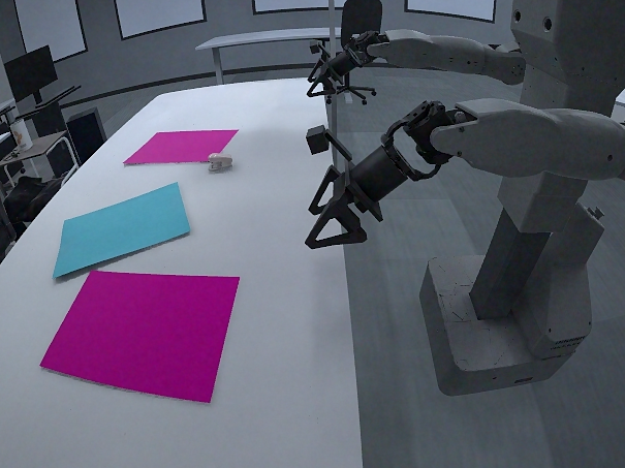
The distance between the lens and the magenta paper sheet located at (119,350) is 416 millimeters.
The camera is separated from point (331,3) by 1264 millimeters.
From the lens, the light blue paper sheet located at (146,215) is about 669 millimeters away.
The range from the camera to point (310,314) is 467 millimeters.
